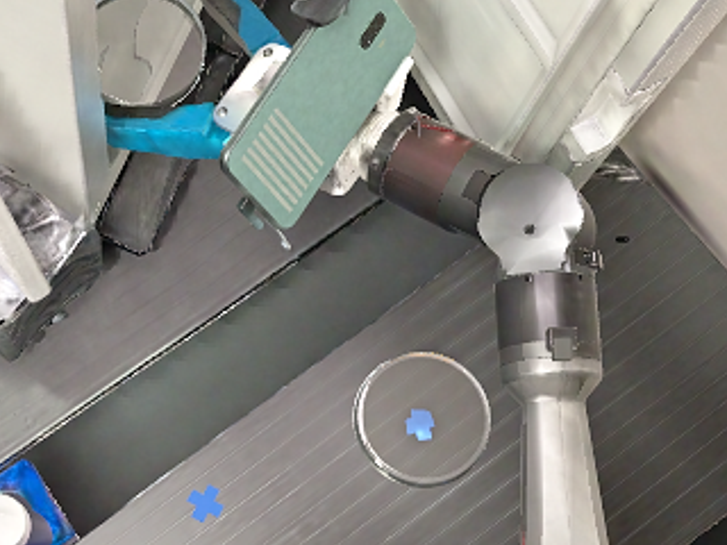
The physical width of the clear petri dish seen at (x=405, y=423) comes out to 95 mm.
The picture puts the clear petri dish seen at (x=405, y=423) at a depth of 1096 mm.
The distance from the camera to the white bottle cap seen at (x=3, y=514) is 1058 mm.
